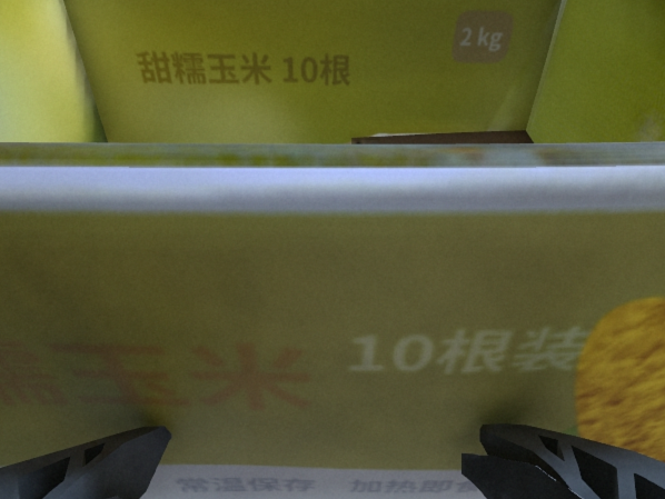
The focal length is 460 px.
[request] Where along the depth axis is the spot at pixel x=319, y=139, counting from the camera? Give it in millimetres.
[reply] ~325 millimetres
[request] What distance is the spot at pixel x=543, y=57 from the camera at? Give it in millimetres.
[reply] ~292 millimetres
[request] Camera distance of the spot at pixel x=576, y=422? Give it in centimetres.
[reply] ~11.5 centimetres
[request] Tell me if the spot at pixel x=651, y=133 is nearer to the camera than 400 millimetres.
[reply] yep
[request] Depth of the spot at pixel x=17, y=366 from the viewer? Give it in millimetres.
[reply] ~99 millimetres
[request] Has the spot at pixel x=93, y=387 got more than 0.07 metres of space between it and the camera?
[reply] yep
